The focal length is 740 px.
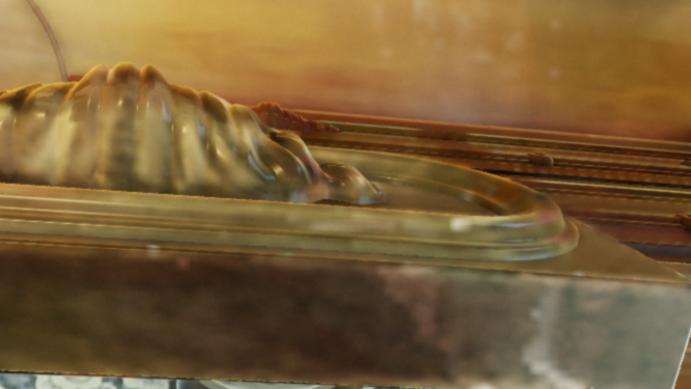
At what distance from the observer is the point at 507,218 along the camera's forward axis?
0.395 feet

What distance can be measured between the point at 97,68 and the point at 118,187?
0.068 ft

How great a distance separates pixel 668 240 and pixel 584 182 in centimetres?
21.9

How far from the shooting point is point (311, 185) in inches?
5.06

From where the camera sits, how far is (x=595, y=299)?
0.114 m

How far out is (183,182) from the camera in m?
0.119

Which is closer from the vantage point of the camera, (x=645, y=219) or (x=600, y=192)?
(x=645, y=219)

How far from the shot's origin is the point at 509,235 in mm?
119

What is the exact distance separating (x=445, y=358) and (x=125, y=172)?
0.190 ft

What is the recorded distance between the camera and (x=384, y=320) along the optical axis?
0.108 metres

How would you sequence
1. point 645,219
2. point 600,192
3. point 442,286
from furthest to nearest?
1. point 600,192
2. point 645,219
3. point 442,286

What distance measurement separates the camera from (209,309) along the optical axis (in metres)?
0.102

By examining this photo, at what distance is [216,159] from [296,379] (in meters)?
0.038

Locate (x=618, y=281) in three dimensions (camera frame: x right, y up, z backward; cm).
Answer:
(4.0, -1.3, -11.5)

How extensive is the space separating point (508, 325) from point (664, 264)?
38.1cm

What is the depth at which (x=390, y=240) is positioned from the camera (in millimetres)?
111

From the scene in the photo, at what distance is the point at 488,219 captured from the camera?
4.66 inches

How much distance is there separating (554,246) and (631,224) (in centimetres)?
45.1

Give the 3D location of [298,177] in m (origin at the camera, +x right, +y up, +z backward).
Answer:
(-0.008, 0.003, -0.126)

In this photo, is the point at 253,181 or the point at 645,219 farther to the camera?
the point at 645,219

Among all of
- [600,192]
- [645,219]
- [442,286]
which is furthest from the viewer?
[600,192]

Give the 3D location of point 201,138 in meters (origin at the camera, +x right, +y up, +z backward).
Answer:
(-0.024, 0.009, -0.121)

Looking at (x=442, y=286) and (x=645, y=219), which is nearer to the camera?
(x=442, y=286)
